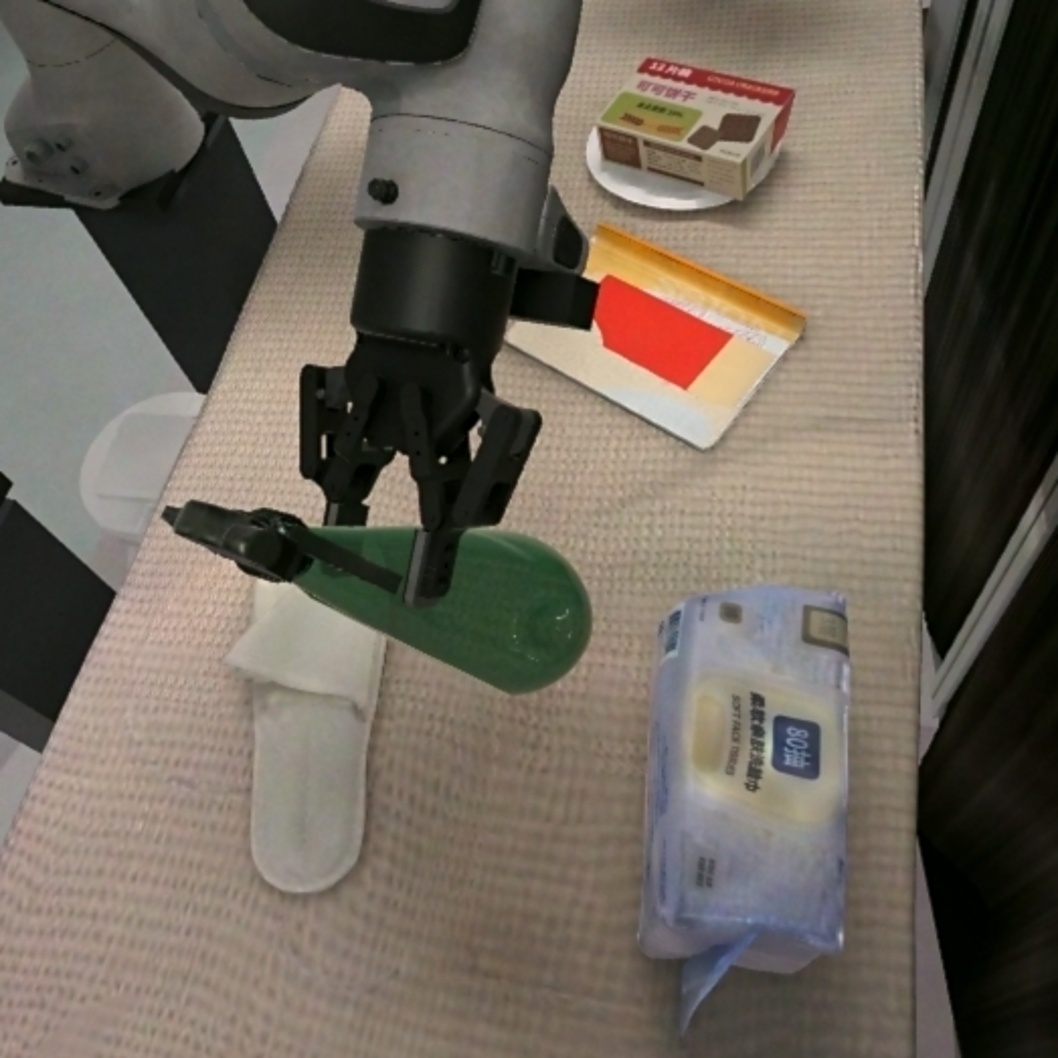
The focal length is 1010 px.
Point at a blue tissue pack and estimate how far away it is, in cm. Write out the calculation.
Location: (745, 905)
Edge pixels: (739, 966), (757, 587)
Size in pixels = √((757 − 739)² + (966 − 587)²) = 379 px
Actual size ≈ 20.9 cm
Distance from the camera = focal length × actual size ÷ size in pixels = 1010 × 20.9 ÷ 379 = 55.7 cm
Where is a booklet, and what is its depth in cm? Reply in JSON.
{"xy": [702, 425], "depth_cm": 78.0}
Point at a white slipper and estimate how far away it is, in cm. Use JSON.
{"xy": [310, 704], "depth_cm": 71.7}
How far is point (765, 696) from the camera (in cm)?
57.2
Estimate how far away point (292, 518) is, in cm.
43.5
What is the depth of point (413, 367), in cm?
47.7
